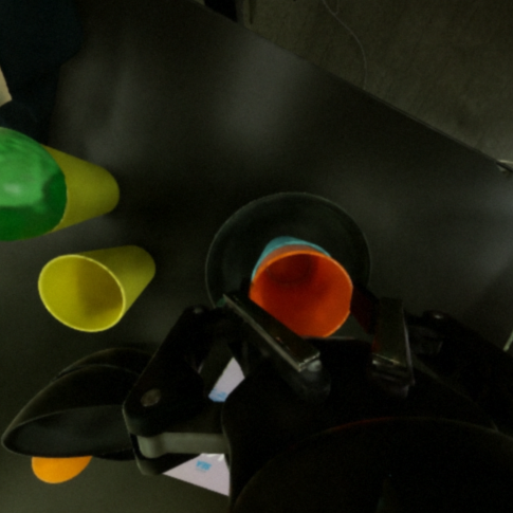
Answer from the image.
the black bowl @ (72, 428) fingertip range = 15 in
the yellow cup @ (81, 291) fingertip range = 9 in
